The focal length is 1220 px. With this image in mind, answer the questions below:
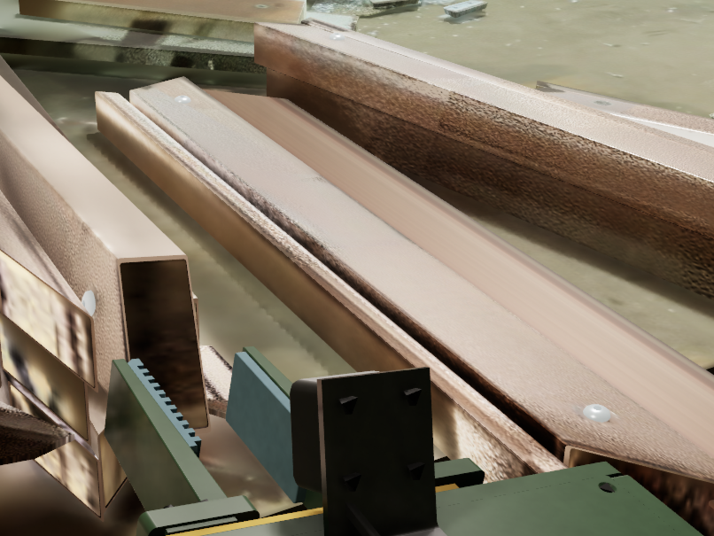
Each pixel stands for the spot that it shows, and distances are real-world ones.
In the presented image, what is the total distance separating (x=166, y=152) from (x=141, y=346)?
0.217m

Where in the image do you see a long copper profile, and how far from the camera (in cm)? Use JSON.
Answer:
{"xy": [477, 139], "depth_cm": 56.8}

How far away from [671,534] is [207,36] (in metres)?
0.536

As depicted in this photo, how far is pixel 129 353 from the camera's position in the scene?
1.189ft

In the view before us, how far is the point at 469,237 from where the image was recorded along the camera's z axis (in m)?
0.499

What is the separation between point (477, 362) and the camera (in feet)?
1.284

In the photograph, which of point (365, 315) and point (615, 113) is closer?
point (365, 315)

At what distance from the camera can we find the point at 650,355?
417mm

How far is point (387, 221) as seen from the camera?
1.681 ft

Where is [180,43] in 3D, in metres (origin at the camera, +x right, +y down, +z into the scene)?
(-0.107, -0.136, 0.741)

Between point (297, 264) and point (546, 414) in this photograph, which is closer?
point (546, 414)

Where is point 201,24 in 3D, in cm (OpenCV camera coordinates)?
(-9.5, -14.9, 74.7)

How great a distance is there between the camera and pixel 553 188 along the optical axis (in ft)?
1.778

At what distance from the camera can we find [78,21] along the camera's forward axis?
0.780 metres

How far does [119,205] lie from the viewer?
1.374ft

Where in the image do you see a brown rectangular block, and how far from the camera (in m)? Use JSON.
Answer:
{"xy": [99, 4], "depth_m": 0.764}

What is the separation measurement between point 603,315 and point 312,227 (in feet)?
0.393

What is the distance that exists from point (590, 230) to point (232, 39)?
30.3 centimetres

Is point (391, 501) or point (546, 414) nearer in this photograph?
point (391, 501)
